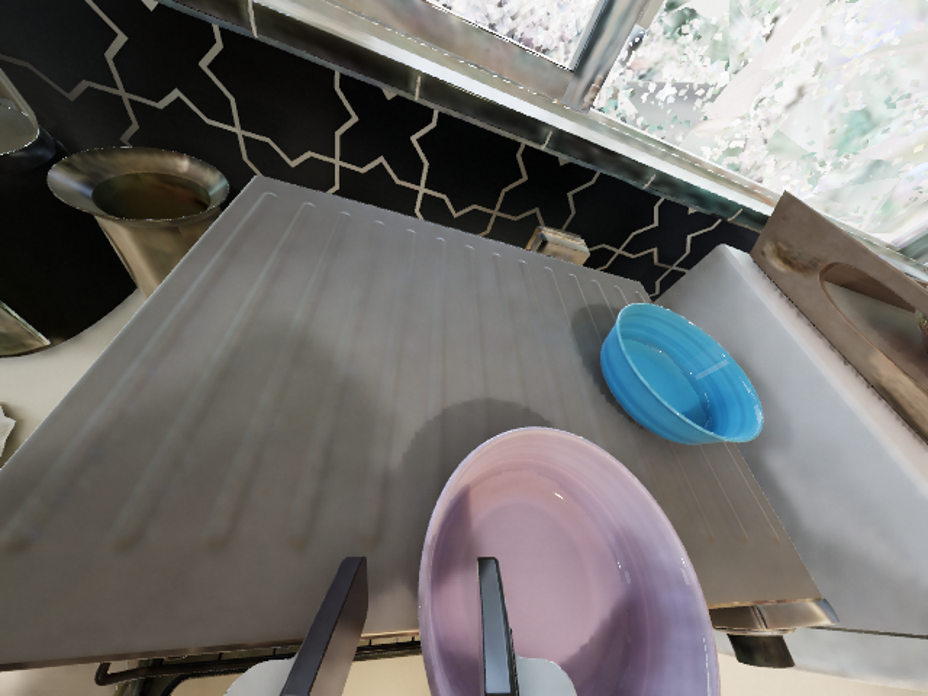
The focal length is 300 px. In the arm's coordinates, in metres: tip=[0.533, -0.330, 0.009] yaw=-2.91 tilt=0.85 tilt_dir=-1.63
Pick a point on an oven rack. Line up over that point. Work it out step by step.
Oven rack: pixel (196, 666)
Going straight down, the gripper lands at: (404, 580)
Offset right in the picture ≈ -0.090 m
Offset up in the picture ≈ -0.036 m
Picture right, in the arm's axes = (cos(yaw), sin(yaw)) = (cos(-2.91), sin(-2.91)) = (-0.973, -0.230)
Picture up, in the arm's axes = (-sin(yaw), cos(yaw)) = (0.230, -0.973)
Move = offset right × picture right + offset up × picture up = -0.090 × (-0.973, -0.230) + (-0.036) × (0.230, -0.973) = (0.079, 0.056) m
Target = tip + move = (0.533, -0.330) + (0.079, 0.056) = (0.612, -0.274) m
Distance to move = √(0.079² + 0.056²) = 0.097 m
Already lined up (within 0.02 m)? 0.097 ≥ 0.02, so no
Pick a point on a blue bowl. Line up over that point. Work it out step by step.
Blue bowl: pixel (693, 392)
Going straight down, the gripper lands at: (404, 580)
Offset right in the picture ≈ 0.227 m
Offset up in the picture ≈ 0.126 m
Picture right, in the arm's axes = (cos(yaw), sin(yaw)) = (cos(-2.91), sin(-2.91)) = (-0.973, -0.230)
Picture up, in the arm's axes = (-sin(yaw), cos(yaw)) = (0.230, -0.973)
Move = offset right × picture right + offset up × picture up = 0.227 × (-0.973, -0.230) + 0.126 × (0.230, -0.973) = (-0.192, -0.175) m
Target = tip + move = (0.533, -0.330) + (-0.192, -0.175) = (0.341, -0.505) m
Distance to move = √((-0.192)² + (-0.175)²) = 0.260 m
Already lined up (within 0.02 m)? 0.260 ≥ 0.02, so no
